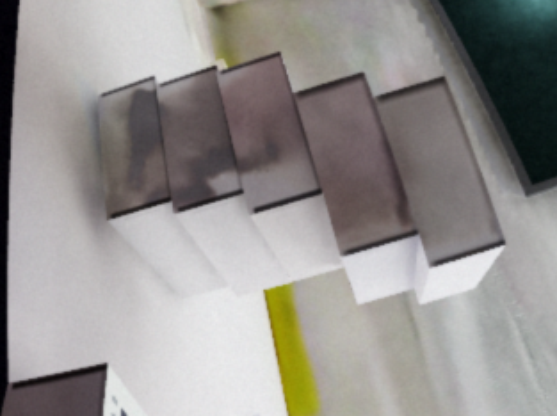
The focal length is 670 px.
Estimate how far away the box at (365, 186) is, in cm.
41.9
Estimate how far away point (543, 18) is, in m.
1.18
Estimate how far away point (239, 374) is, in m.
0.73
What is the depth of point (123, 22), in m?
0.69
